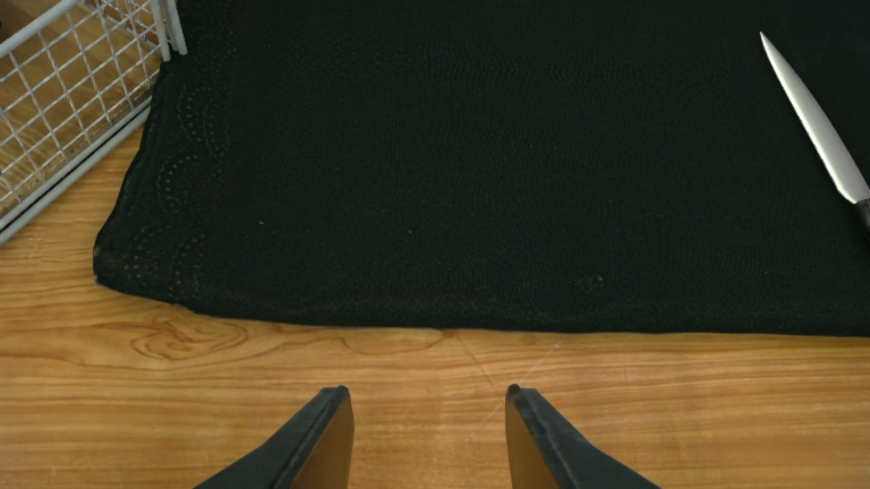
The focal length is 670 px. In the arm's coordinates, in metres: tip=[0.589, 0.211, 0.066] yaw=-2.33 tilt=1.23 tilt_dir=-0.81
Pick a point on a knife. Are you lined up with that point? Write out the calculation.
Knife: at (858, 186)
Spot straight below the gripper: (382, 476)
Offset right in the picture ≈ 0.249 m
Offset up in the picture ≈ 0.150 m
Picture right, in the arm's axes = (cos(yaw), sin(yaw)) = (cos(-2.33), sin(-2.33)) = (-0.688, -0.725)
Picture up, in the arm's axes = (-sin(yaw), cos(yaw)) = (0.725, -0.688)
Move = offset right · picture right + offset up · picture up = 0.249 · (-0.688, -0.725) + 0.150 · (0.725, -0.688) = (-0.063, -0.284) m
New position = tip + move = (0.589, 0.211) + (-0.063, -0.284) = (0.526, -0.073) m
Length of the move = √((-0.063)² + (-0.284)²) = 0.291 m
Lined up (within 0.02 m)? 0.291 ≥ 0.02, so no
